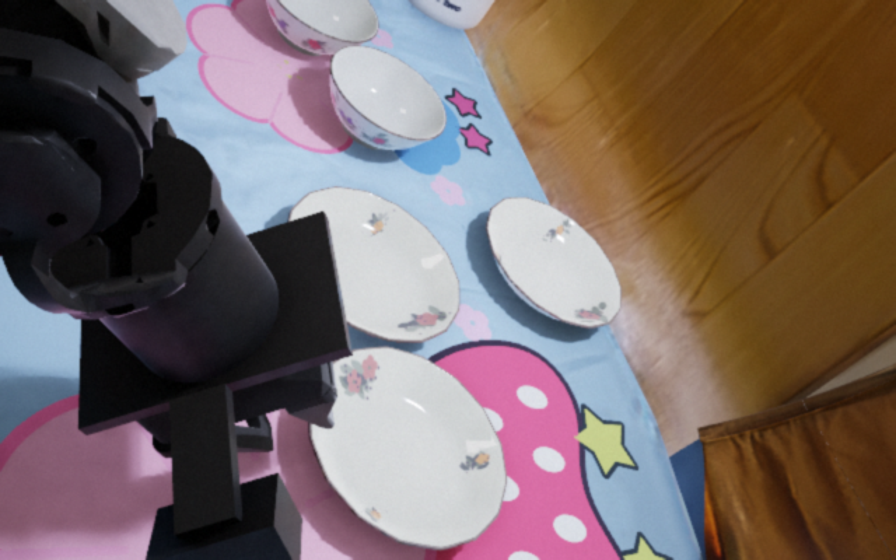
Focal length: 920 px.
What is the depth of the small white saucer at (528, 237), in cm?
64.0
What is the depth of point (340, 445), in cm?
45.9
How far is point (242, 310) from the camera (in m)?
0.32
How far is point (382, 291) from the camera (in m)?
0.55
